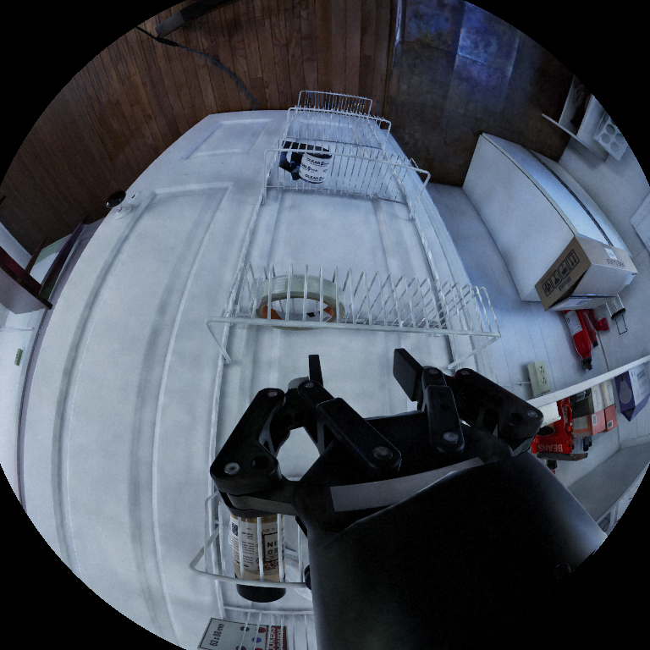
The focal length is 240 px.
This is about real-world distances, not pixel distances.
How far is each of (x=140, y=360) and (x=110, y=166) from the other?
5.064ft

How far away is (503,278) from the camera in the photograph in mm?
815

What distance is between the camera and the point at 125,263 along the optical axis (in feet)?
1.075

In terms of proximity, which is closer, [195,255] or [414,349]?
[414,349]

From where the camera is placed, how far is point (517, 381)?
0.629 metres

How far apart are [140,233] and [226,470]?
50.3cm

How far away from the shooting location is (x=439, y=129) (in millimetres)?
822

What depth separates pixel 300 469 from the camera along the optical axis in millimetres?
237

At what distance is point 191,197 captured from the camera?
0.420 meters

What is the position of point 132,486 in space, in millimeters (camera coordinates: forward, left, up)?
(189, 242, -202)

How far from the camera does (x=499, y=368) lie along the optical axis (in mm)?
653

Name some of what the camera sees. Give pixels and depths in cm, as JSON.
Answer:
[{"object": "brown cardboard box", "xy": [585, 267], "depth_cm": 40.0}, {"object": "red fire extinguisher", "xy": [581, 335], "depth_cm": 61.4}]

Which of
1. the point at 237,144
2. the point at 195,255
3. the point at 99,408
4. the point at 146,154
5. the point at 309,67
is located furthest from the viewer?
the point at 146,154

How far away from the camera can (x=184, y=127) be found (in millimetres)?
774

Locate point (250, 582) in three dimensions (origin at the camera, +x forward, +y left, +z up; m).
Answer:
(0.089, 0.048, -0.168)

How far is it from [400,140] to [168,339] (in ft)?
4.146

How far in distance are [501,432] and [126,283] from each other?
0.485 metres

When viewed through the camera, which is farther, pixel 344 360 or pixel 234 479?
pixel 344 360
